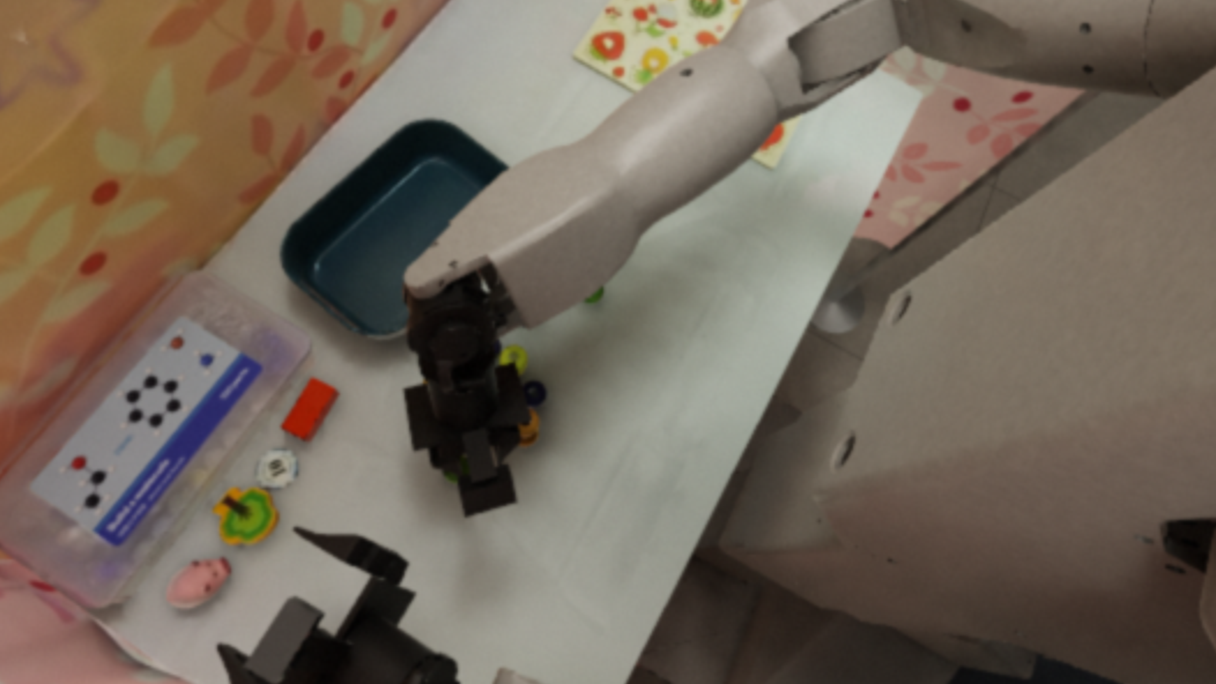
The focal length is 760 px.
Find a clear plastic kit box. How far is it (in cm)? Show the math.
Pixel: (137, 467)
Edges: (83, 388), (214, 490)
Span in pixels = sqrt((214 - 83)^2 + (490 - 388)^2) = 166 px
Actual span: about 15.3 cm
Depth = focal length * actual span / span in pixels = 760 * 15.3 / 166 = 70.0 cm
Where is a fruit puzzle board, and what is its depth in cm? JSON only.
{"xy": [616, 15], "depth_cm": 100.9}
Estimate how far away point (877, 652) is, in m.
1.042
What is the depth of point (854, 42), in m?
0.657
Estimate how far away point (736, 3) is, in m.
1.045
